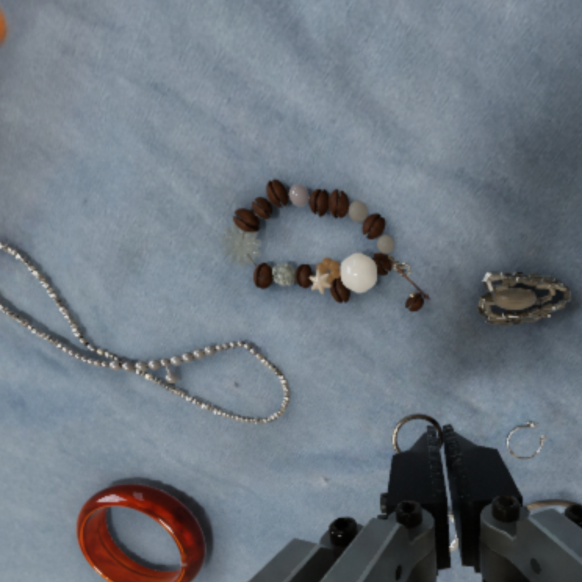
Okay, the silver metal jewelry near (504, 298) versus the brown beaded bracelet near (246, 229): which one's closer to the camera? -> Going with the silver metal jewelry.
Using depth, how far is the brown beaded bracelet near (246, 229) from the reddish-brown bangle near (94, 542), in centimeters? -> They're about 21.0 centimetres apart.
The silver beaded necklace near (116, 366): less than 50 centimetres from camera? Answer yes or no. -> yes
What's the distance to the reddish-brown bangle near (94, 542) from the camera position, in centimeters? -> Somewhere near 22.8 centimetres.
